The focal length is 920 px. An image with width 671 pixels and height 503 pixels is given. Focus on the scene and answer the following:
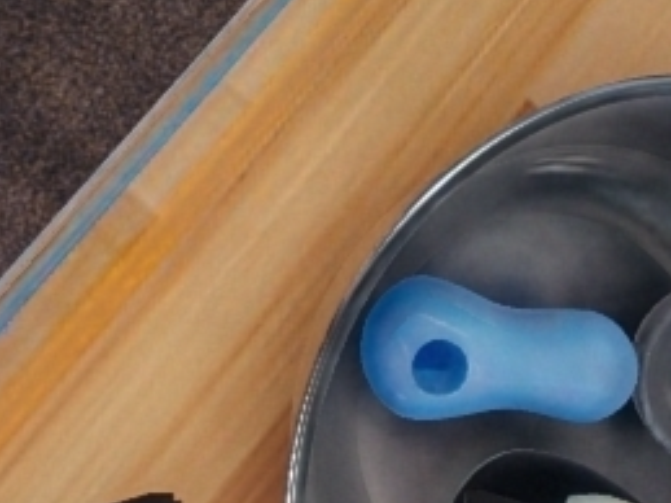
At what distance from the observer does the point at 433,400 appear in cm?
15.4

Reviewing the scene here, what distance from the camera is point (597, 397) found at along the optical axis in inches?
6.27

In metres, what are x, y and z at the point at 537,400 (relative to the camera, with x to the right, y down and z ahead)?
(0.033, 0.024, 0.158)

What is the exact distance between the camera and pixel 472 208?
17.0 cm

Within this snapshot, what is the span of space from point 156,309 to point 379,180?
0.149ft

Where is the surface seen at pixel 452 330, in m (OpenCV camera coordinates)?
(0.019, 0.012, 0.151)

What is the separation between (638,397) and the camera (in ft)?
0.554

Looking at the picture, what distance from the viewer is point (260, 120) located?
161 millimetres

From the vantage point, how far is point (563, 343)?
157 millimetres

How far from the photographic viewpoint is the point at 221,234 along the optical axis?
0.161m

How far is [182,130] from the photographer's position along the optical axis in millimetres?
158

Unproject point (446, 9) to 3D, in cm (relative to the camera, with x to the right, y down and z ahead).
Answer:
(2.1, -4.6, 16.8)

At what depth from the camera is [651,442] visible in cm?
18.5
